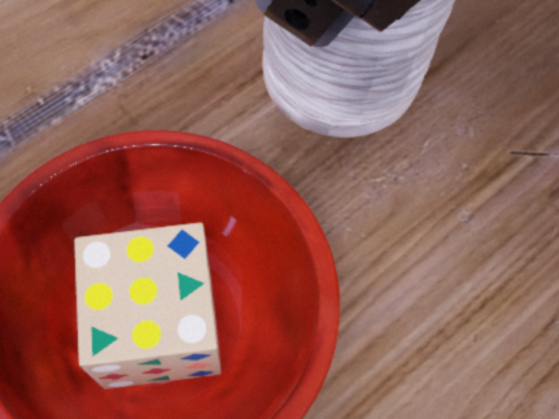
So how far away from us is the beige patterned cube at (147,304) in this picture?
Approx. 292 mm.
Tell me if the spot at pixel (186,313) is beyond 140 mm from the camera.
Yes.
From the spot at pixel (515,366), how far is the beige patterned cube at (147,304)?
Approx. 187 mm.
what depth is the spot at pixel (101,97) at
Approx. 406 mm.
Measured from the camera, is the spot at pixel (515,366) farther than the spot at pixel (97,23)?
No.
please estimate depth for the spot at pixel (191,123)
Approx. 403 mm.
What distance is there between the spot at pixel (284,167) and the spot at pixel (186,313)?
Approx. 130 mm.
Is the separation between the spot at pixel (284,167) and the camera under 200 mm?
No.
